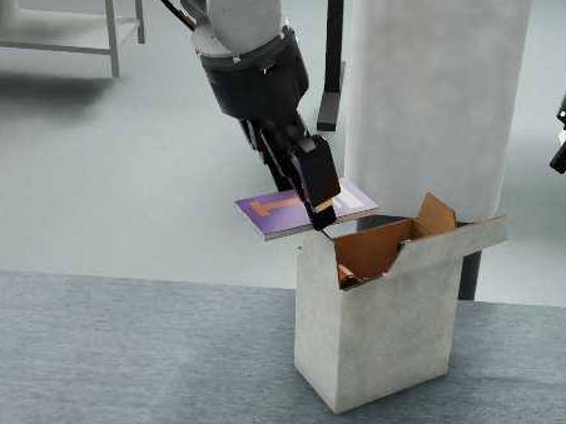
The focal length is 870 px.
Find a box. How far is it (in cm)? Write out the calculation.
Location: (362, 357)
Endpoints: (379, 226), (428, 379)
Apparent size = sqrt((428 - 379)^2 + (379 - 226)^2) = 161 px
Actual size: about 16.7 cm
Depth = focal length * actual size / apparent size = 870 * 16.7 / 161 = 90.2 cm
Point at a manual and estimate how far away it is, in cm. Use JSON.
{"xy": [269, 219], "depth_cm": 74.0}
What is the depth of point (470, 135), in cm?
109.5
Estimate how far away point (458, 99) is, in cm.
107.0
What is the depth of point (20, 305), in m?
0.95
